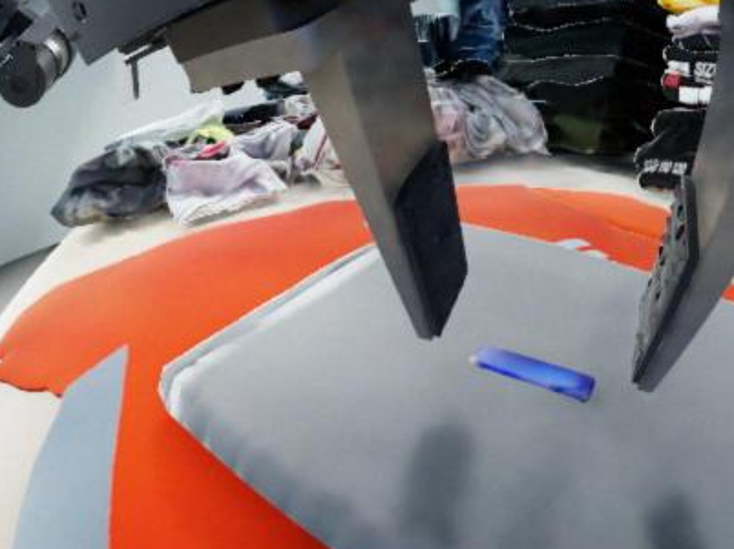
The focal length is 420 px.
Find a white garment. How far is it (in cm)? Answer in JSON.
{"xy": [192, 168], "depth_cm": 38.5}
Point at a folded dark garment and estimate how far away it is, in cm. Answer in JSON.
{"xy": [557, 70], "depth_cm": 51.4}
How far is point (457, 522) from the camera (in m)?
0.080
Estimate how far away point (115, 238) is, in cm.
35.4
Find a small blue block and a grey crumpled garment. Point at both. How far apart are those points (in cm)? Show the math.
Small blue block: at (566, 385), depth ≈ 11.7 cm
Grey crumpled garment: at (134, 186), depth ≈ 38.8 cm
Difference in the image plane ≈ 42.3 cm
Depth difference = 38.8 − 11.7 = 27.1 cm
Total distance = √(difference in the image plane² + depth difference²) = √(42.3² + 27.1²) = 50.2 cm
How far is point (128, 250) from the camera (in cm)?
31.4
